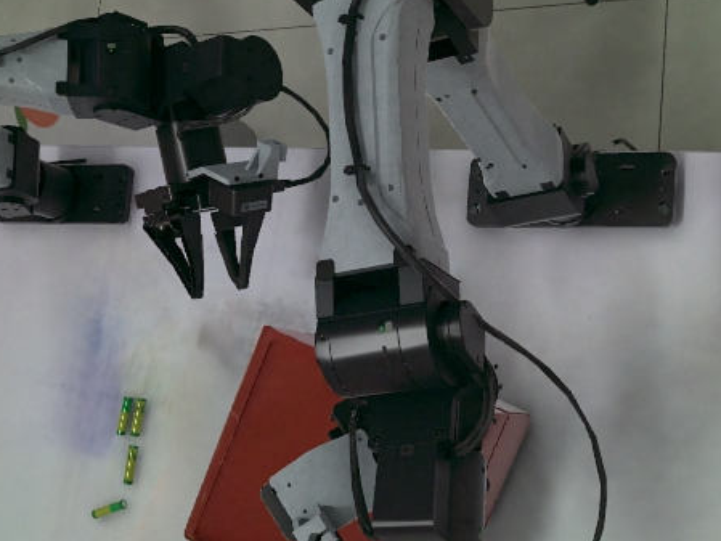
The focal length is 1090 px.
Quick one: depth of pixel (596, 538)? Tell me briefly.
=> Close to 25.1 inches.
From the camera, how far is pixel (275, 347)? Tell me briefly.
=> Estimated at 35.8 inches.
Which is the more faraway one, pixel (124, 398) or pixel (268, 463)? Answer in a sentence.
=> It's pixel (124, 398).
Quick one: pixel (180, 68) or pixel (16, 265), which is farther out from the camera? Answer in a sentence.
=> Pixel (16, 265) is more distant.
